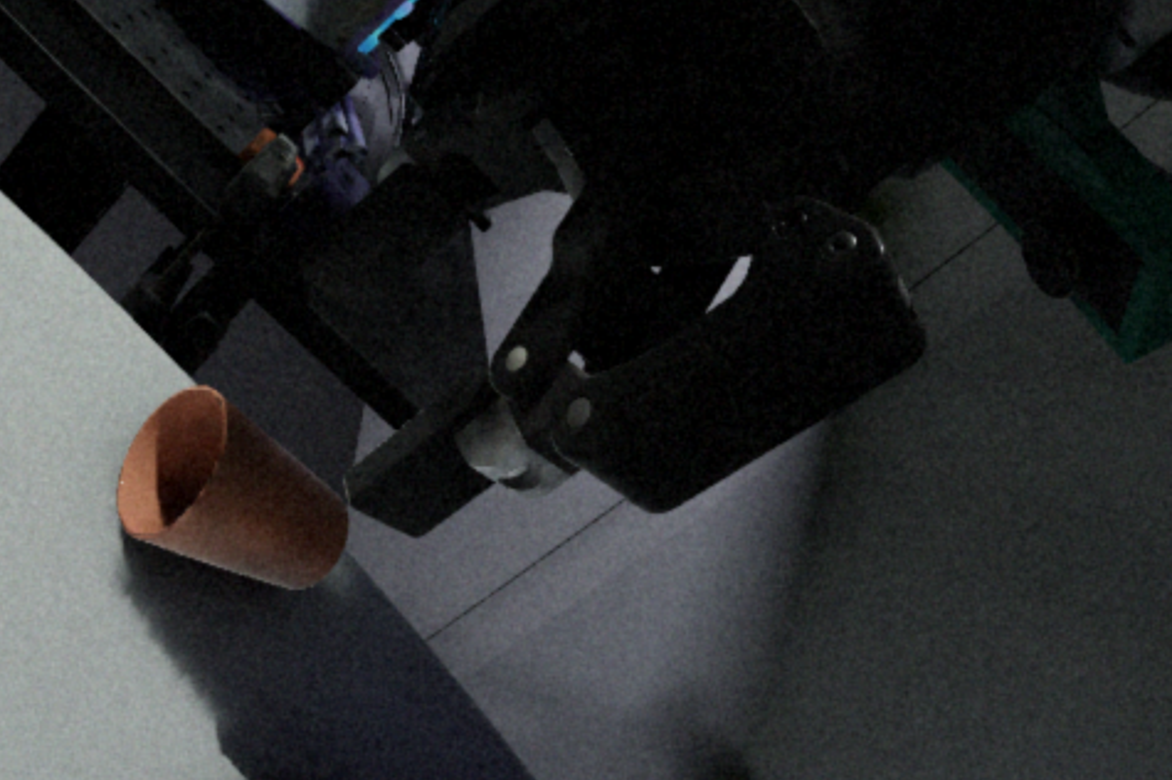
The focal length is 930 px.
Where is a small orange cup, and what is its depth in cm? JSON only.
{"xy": [220, 487], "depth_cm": 20.4}
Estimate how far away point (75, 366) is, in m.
0.23
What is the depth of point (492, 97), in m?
0.19
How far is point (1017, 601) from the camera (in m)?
0.90
